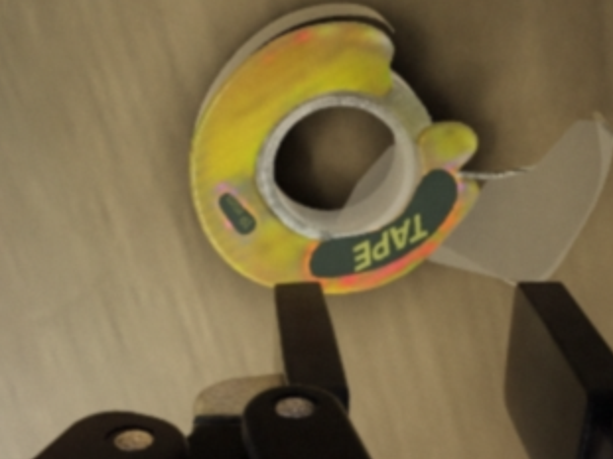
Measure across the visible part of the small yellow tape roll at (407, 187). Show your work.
Physical size ≈ 7.6 cm
Endpoints: (206, 96), (563, 258)
Size in the image = √((563 - 206)² + (258 - 96)²) = 392 px
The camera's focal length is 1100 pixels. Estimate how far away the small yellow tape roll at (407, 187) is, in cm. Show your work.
Distance = focal length · physical size / size in the image = 1100 · 7.6 / 392 = 21.3 cm
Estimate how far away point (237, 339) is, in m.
0.238
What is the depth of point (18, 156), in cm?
21.9
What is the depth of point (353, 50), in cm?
19.7
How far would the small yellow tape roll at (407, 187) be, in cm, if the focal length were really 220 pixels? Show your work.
Distance = focal length · physical size / size in the image = 220 · 7.6 / 392 = 4.3 cm
